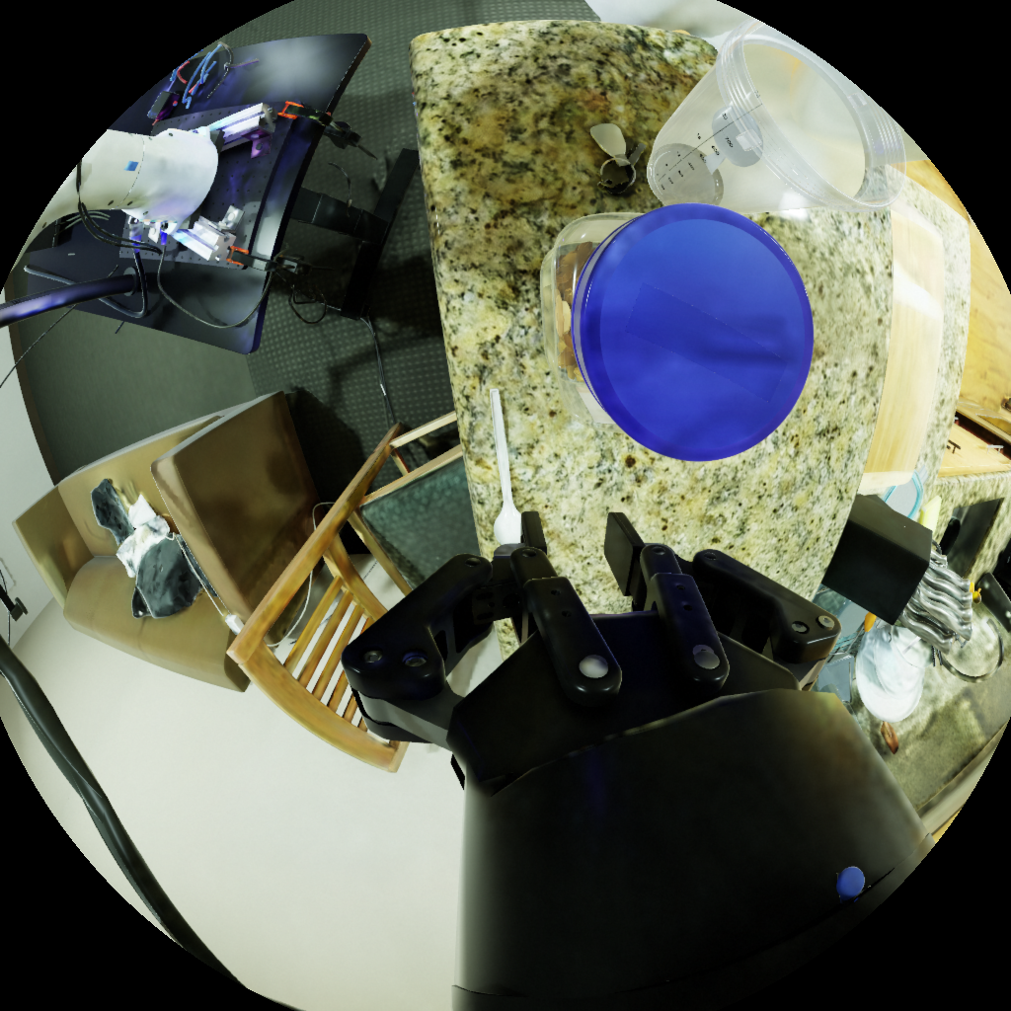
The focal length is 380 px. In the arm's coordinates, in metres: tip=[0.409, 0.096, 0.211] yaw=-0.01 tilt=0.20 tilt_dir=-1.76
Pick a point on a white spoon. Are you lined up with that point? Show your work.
White spoon: pixel (506, 524)
Where the gripper would land: (547, 411)
Error right in the picture ≈ -0.036 m
Error up in the picture ≈ -0.111 m
Picture right, in the arm's axes = (cos(yaw), sin(yaw)) = (cos(-0.01), sin(-0.01)) = (1.000, -0.010)
Picture up, in the arm's axes = (-sin(yaw), cos(yaw)) = (0.010, 1.000)
Move = error right × picture right + error up × picture up = -0.036 × (1.000, -0.010) + (-0.111) × (0.010, 1.000) = (-0.037, -0.111) m
New position = tip + move = (0.409, 0.096) + (-0.037, -0.111) = (0.372, -0.015) m
Distance to move = √((-0.037)² + (-0.111)²) = 0.117 m
Lined up (within 0.02 m)? 0.117 ≥ 0.02, so no
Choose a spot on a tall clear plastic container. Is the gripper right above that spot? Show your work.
Tall clear plastic container: pixel (704, 143)
Where the gripper would land: (547, 411)
Error right in the picture ≈ 0.070 m
Error up in the picture ≈ 0.197 m
Picture right, in the arm's axes = (cos(yaw), sin(yaw)) = (cos(-0.01), sin(-0.01)) = (1.000, -0.010)
Picture up, in the arm's axes = (-sin(yaw), cos(yaw)) = (0.010, 1.000)
Move = error right × picture right + error up × picture up = 0.070 × (1.000, -0.010) + 0.197 × (0.010, 1.000) = (0.072, 0.196) m
New position = tip + move = (0.409, 0.096) + (0.072, 0.196) = (0.481, 0.292) m
Distance to move = √(0.072² + 0.196²) = 0.209 m
Lined up (within 0.02 m)? 0.209 ≥ 0.02, so no
